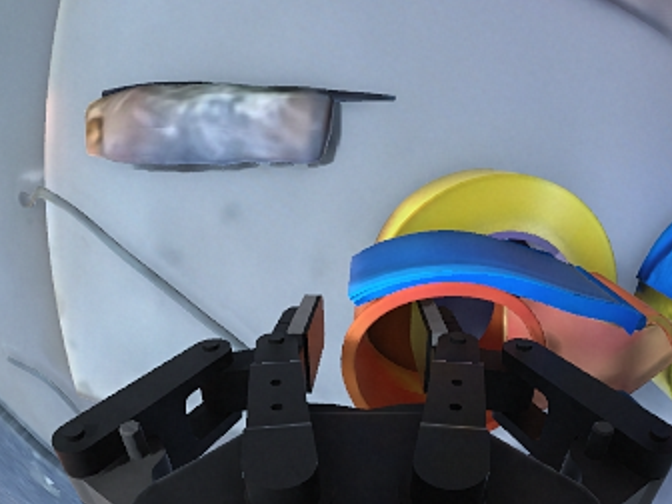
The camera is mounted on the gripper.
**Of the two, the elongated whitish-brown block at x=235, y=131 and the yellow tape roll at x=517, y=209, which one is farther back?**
elongated whitish-brown block

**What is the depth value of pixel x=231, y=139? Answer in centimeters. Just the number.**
19.8

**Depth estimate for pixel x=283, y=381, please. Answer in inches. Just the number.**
3.2

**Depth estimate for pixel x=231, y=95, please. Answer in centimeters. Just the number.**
19.6

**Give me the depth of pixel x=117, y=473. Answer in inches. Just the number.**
2.6

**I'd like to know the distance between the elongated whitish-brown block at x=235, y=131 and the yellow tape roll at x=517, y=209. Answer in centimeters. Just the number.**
14.5

